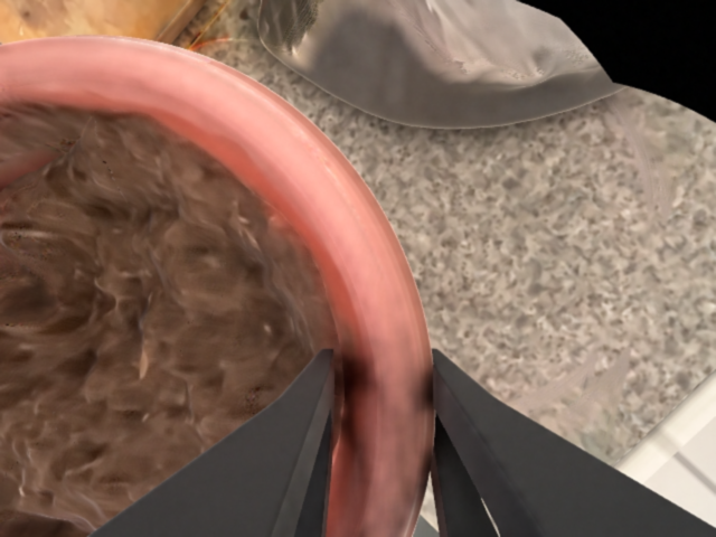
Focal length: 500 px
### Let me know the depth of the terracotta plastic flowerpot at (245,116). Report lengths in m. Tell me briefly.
The terracotta plastic flowerpot at (245,116) sits about 0.105 m away.

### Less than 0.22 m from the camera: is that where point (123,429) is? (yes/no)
Yes

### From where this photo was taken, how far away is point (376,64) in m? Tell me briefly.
It's roughly 0.232 m from the lens.

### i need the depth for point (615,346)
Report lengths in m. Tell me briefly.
The depth is 0.256 m.

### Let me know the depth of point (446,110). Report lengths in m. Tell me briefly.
It's about 0.241 m away.

